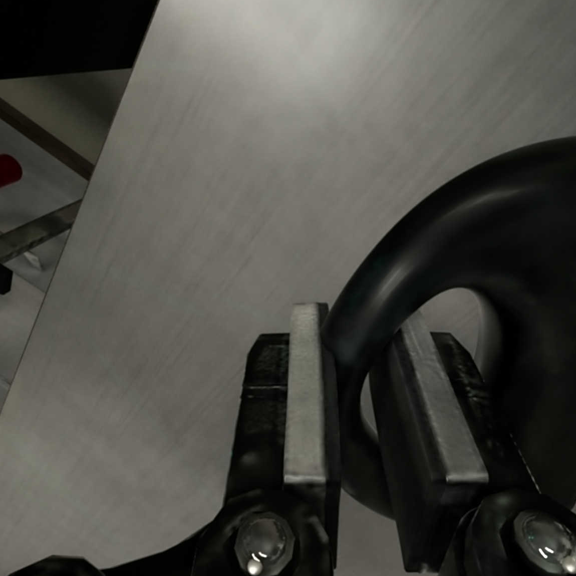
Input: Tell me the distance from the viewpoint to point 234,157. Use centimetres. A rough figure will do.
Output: 18 cm
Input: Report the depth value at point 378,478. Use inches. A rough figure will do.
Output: 3 in
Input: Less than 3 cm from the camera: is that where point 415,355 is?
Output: no
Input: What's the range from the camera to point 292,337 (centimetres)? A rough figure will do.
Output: 7 cm
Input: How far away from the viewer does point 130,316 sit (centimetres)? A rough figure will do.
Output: 23 cm
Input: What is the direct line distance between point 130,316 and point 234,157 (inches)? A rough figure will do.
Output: 4 in
